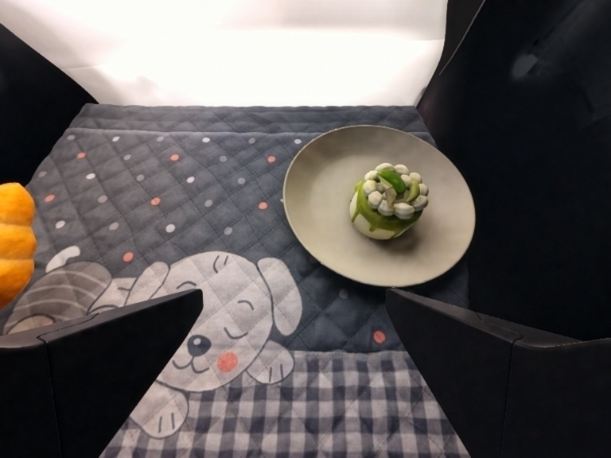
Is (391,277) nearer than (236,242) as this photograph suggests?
Yes

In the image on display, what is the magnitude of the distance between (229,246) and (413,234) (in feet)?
0.654

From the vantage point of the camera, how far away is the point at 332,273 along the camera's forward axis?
0.195 m

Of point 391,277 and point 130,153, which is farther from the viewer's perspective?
point 130,153

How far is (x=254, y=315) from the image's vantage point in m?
0.179

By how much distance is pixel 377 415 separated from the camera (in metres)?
0.150

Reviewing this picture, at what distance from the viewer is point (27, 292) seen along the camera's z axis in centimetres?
18.8

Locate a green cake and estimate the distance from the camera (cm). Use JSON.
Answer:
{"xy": [387, 187], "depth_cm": 15.9}

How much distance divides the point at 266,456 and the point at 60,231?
0.998 ft

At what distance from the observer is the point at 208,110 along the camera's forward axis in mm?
294

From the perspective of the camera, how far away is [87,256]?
20.2 centimetres

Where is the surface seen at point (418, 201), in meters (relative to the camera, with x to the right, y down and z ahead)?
(0.098, -0.024, 0.164)

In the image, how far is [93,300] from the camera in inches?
7.26

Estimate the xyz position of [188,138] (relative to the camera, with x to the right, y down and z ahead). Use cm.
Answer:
(-16.4, -12.7, 26.9)

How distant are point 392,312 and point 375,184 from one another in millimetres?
122

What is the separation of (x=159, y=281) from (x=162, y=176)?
13.5cm

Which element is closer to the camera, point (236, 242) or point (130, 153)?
point (236, 242)

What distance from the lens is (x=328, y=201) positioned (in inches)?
8.82
